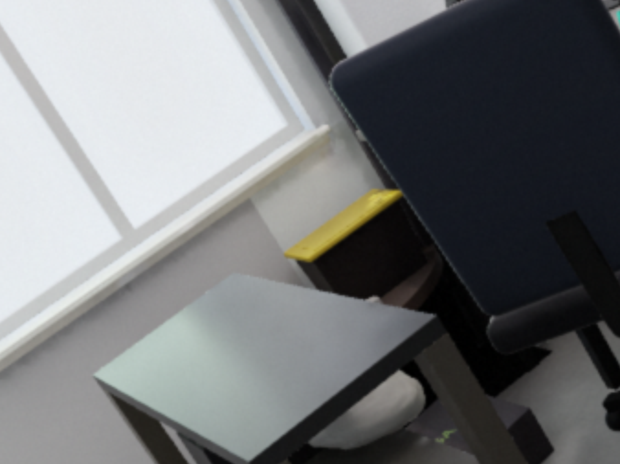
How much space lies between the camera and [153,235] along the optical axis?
366.8 cm

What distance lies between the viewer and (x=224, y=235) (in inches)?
144.24

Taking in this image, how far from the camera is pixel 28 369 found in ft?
11.49

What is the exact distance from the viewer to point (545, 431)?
10.861 ft

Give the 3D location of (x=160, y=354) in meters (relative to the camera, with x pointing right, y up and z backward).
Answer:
(-0.316, -0.260, -3.078)

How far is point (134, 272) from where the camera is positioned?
356.6 cm

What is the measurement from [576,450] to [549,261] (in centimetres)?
79.2

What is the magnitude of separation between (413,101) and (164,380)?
85.3 cm

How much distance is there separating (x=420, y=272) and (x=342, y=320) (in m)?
1.02

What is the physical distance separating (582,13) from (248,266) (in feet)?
5.30

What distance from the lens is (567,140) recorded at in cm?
237.0

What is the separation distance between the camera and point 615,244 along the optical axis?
2.46 metres

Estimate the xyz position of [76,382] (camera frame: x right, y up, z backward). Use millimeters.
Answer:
(-569, -366, -3546)

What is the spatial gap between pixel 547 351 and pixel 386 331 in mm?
1318

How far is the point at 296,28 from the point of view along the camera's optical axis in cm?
363.4

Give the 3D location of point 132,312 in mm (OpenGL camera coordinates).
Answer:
(-436, -199, -3588)

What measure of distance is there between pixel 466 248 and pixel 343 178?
4.139 ft

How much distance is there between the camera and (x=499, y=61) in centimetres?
232.1
